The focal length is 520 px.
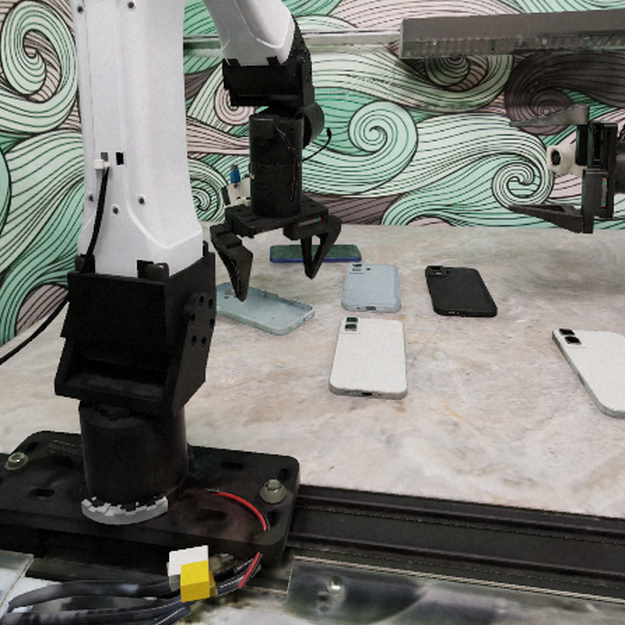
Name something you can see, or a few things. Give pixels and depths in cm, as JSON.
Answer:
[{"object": "black phone case", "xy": [467, 281], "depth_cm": 72.2}]

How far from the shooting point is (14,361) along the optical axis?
1.839 feet

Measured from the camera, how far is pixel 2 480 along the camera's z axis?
0.370 metres

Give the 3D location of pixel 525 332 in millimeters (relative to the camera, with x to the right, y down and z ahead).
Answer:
(232, 3, 614)

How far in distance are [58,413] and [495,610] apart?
1.178 feet

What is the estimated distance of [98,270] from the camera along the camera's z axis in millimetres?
303

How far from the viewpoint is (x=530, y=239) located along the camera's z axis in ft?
3.040

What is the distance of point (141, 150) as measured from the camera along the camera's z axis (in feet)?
0.881

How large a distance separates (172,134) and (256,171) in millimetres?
234

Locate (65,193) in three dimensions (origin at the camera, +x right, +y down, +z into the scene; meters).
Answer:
(-0.375, -0.190, 0.738)

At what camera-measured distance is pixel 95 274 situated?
0.301 meters

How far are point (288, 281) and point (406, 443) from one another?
35.9cm

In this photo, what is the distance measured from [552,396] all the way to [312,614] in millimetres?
290

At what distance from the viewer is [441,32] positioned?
0.763 meters

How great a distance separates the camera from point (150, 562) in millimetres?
359
